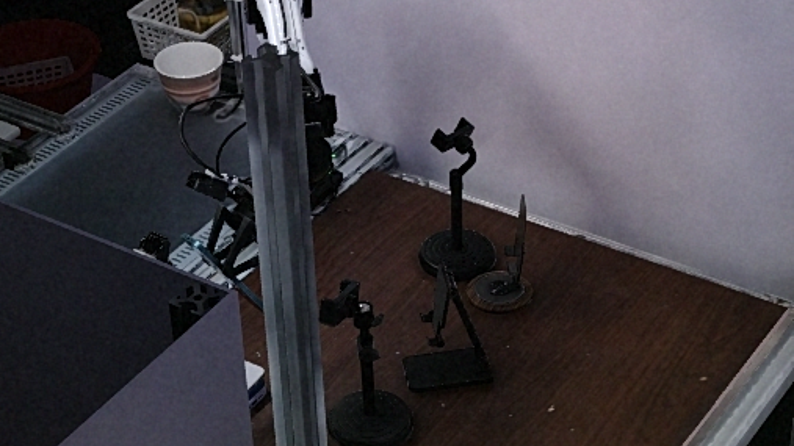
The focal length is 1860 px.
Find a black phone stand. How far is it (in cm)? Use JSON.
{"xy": [362, 410], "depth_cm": 244.1}
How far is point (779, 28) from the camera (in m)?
2.458
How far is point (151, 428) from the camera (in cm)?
123.4
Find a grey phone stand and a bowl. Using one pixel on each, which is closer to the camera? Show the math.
Grey phone stand: at (498, 293), depth ≈ 264.3 cm
Bowl: at (196, 82), depth ≈ 303.7 cm
Depths: 264.3 < 303.7
Answer: grey phone stand
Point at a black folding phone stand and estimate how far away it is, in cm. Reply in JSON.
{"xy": [461, 366], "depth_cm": 252.2}
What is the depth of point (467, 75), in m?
2.823
